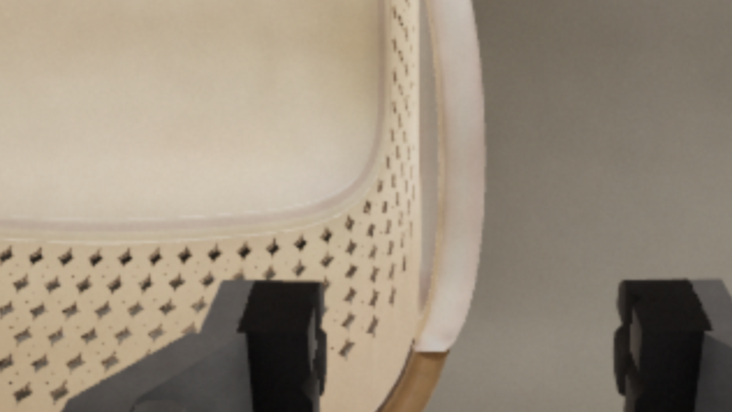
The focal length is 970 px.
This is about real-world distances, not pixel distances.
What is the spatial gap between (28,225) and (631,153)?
0.256m

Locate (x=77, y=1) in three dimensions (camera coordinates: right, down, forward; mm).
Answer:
(-109, -78, 378)

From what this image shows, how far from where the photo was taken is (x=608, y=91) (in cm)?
38.8

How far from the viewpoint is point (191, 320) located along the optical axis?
0.373 metres

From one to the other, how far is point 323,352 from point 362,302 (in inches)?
7.90

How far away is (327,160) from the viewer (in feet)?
1.325

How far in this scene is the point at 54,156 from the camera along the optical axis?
1.341 feet

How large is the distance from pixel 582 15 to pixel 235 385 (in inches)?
11.20

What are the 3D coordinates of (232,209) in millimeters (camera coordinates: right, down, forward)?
(-56, 1, 418)

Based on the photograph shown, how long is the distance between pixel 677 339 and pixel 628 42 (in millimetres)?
274

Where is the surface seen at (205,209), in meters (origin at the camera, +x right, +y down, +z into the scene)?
(-0.068, 0.001, 0.419)

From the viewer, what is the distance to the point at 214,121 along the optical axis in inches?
15.59

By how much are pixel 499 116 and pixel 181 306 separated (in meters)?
0.147

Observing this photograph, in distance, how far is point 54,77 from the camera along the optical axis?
392 millimetres

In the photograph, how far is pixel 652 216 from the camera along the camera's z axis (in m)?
0.409

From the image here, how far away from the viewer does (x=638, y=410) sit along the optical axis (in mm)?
131

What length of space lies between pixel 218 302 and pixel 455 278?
4.37 inches

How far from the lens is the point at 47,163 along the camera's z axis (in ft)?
1.348
